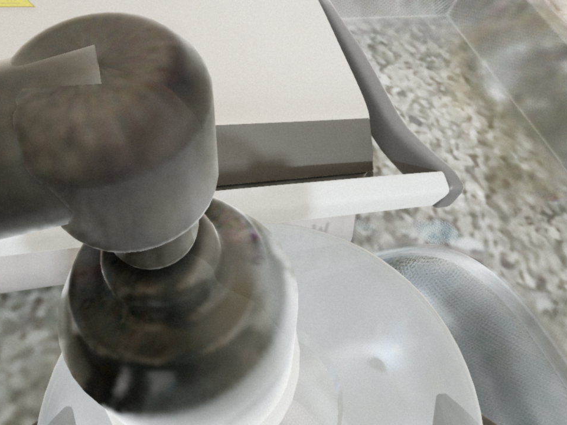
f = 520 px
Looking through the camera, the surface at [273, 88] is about 31.8 centimetres away.
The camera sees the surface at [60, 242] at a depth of 21.8 centimetres.
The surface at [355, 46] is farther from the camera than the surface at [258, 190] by 11.3 centimetres.
